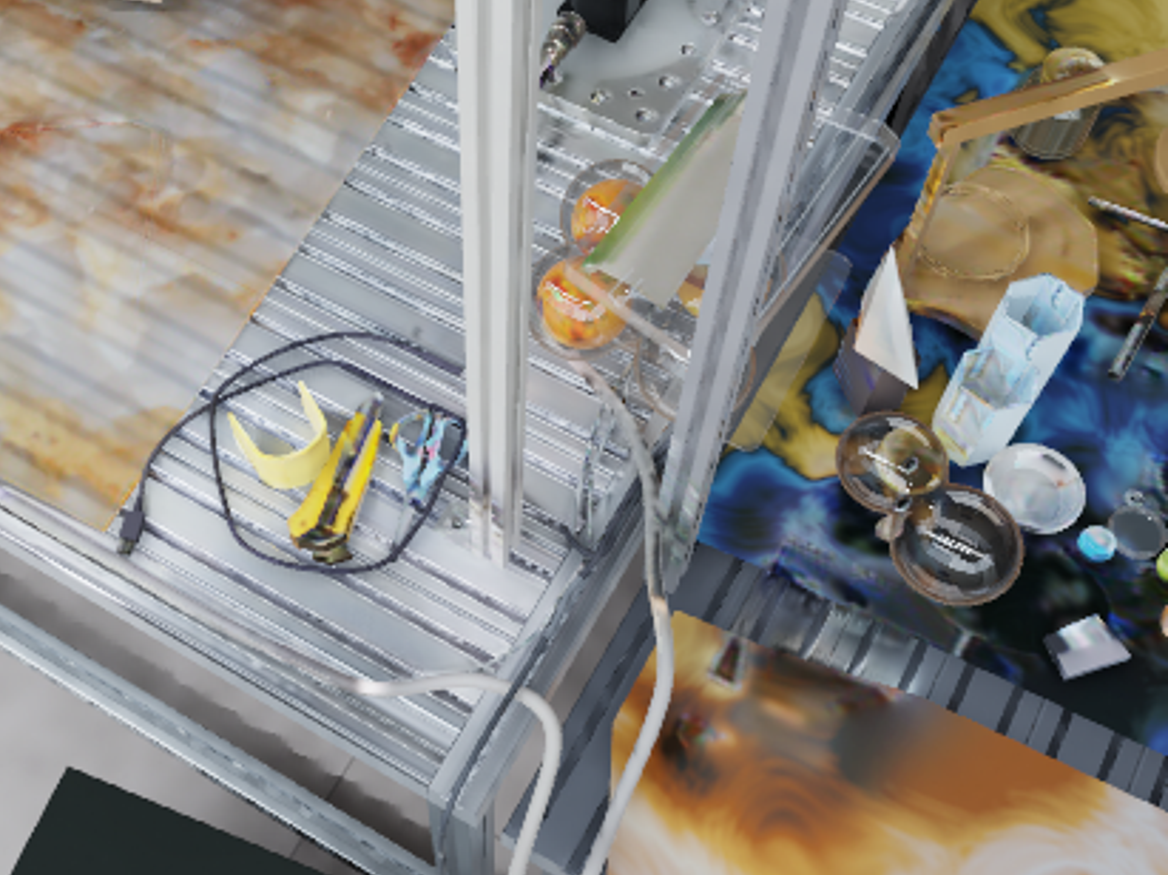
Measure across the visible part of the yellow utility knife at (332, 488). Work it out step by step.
Real size ≈ 11.8 cm
Edge pixels: (314, 559), (350, 420)
Size in the image = √((350 - 314)² + (559 - 420)²) = 144 px
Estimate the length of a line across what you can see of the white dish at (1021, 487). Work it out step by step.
Real size ≈ 8.1 cm
Edge pixels: (1000, 451), (1071, 522)
Size in the image = √((1071 - 1000)² + (522 - 451)²) = 100 px
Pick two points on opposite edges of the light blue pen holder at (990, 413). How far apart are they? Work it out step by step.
Real size ≈ 6.1 cm
Edge pixels: (973, 349), (1039, 390)
Size in the image = √((1039 - 973)² + (390 - 349)²) = 78 px
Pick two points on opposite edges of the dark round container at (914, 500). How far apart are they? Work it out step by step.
Real size ≈ 17.7 cm
Edge pixels: (846, 429), (1003, 592)
Size in the image = √((1003 - 846)² + (592 - 429)²) = 226 px
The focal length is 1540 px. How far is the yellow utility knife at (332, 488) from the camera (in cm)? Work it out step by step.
Depth = focal length × real size / size in the image = 1540 × 11.8 / 144 = 126.2 cm
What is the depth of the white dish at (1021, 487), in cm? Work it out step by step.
Depth = focal length × real size / size in the image = 1540 × 8.1 / 100 = 124.7 cm
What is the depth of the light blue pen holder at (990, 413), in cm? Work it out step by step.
Depth = focal length × real size / size in the image = 1540 × 6.1 / 78 = 120.4 cm
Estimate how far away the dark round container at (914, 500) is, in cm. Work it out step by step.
Depth = focal length × real size / size in the image = 1540 × 17.7 / 226 = 120.6 cm
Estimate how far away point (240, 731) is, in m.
1.89
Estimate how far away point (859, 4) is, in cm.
145.5
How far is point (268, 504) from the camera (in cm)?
121.3
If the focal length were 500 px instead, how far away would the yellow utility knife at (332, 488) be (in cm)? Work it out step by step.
Depth = focal length × real size / size in the image = 500 × 11.8 / 144 = 41.0 cm
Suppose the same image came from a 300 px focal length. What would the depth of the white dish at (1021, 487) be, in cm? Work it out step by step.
Depth = focal length × real size / size in the image = 300 × 8.1 / 100 = 24.3 cm
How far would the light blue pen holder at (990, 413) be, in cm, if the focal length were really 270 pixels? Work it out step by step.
Depth = focal length × real size / size in the image = 270 × 6.1 / 78 = 21.1 cm
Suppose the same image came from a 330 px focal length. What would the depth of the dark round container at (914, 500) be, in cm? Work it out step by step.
Depth = focal length × real size / size in the image = 330 × 17.7 / 226 = 25.8 cm
